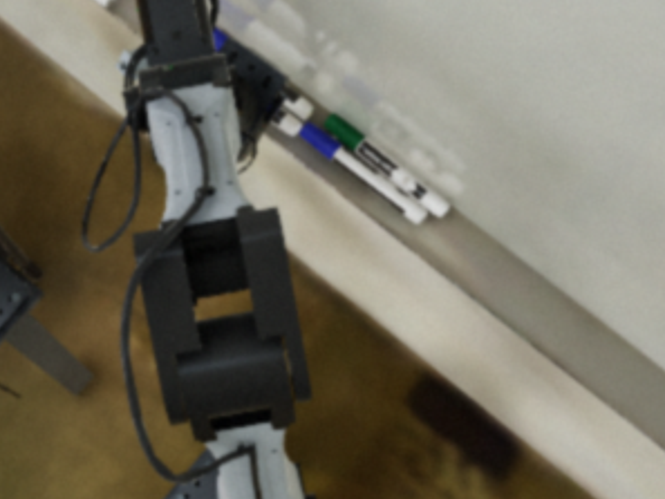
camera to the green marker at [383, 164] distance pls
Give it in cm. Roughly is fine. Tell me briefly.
124 centimeters from the camera.
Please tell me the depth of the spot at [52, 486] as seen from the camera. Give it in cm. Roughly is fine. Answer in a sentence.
It's roughly 196 centimeters from the lens.
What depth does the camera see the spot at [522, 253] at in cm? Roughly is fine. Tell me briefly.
About 122 centimeters from the camera.
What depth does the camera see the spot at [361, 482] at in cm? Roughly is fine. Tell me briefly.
Somewhere near 198 centimeters.
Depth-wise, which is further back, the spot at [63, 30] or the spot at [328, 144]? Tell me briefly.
Farther: the spot at [63, 30]
